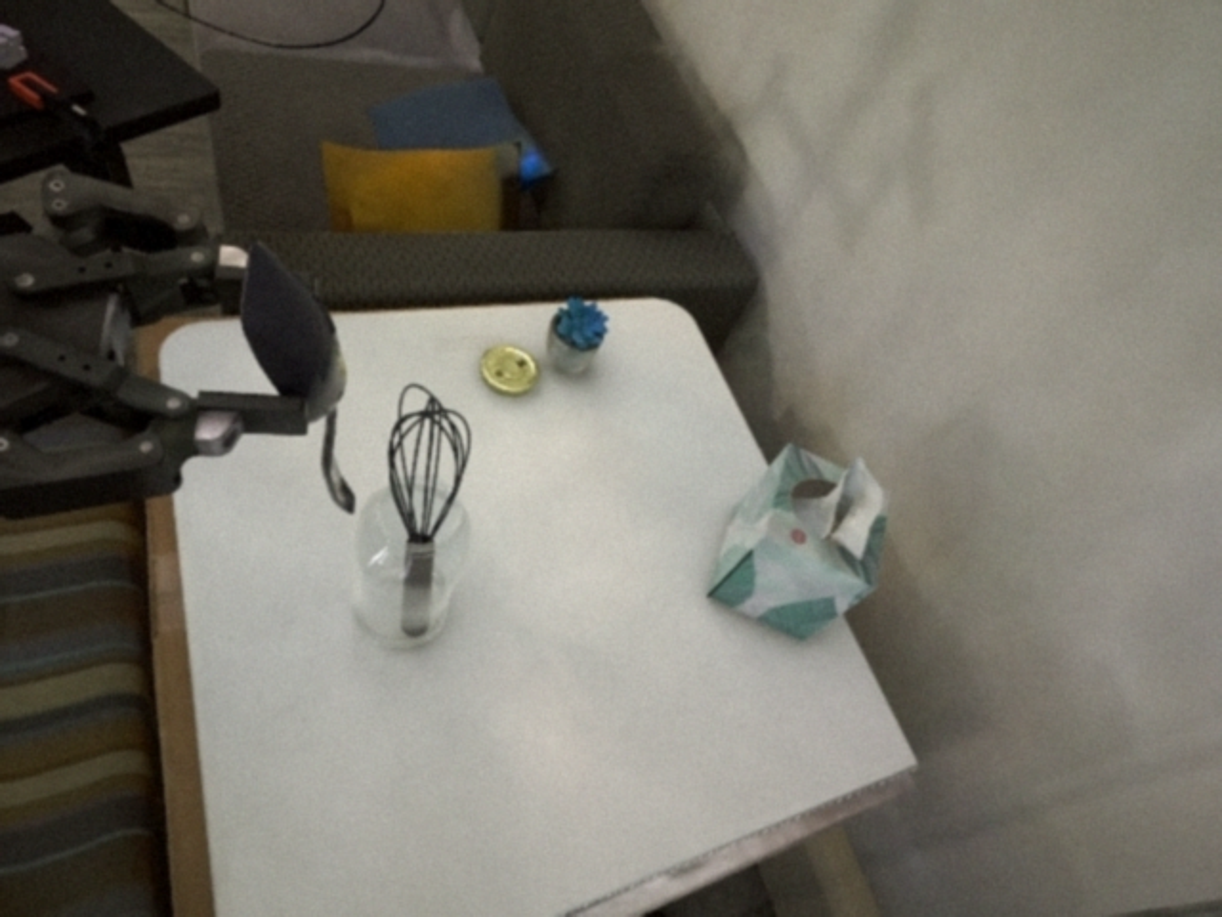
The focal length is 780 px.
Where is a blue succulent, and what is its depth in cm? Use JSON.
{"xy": [571, 352], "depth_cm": 83.2}
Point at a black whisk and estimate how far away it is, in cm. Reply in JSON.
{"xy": [403, 419], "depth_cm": 48.5}
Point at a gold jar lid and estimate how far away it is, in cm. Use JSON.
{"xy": [524, 369], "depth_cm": 84.7}
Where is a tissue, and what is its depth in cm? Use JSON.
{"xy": [852, 501], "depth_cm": 71.5}
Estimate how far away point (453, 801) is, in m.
0.602
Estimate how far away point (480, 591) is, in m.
0.703
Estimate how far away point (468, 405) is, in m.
0.811
